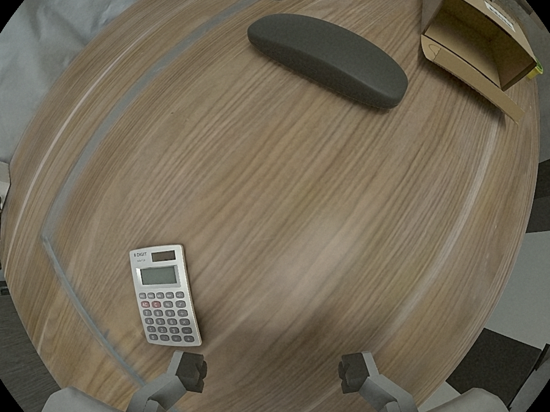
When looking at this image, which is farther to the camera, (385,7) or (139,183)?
(385,7)

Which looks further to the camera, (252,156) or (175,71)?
(175,71)

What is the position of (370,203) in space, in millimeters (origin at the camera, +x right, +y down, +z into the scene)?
(75, -2, 165)

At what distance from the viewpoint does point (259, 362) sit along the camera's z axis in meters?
0.151

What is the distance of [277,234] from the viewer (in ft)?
0.544

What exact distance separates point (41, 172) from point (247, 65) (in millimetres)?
329

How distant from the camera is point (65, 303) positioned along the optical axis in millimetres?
167

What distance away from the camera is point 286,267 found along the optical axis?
16.2 centimetres

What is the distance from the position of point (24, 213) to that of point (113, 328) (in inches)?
10.23

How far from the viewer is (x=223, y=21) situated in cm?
20.7

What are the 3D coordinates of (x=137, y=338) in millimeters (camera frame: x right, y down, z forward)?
(-130, 126, 158)

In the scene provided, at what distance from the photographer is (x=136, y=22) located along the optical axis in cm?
22.7

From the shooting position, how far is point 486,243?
5.92 inches

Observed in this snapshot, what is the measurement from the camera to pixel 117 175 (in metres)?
0.183

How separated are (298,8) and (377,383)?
35.6 cm

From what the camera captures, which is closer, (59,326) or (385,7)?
(59,326)

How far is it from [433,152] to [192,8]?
36.2cm
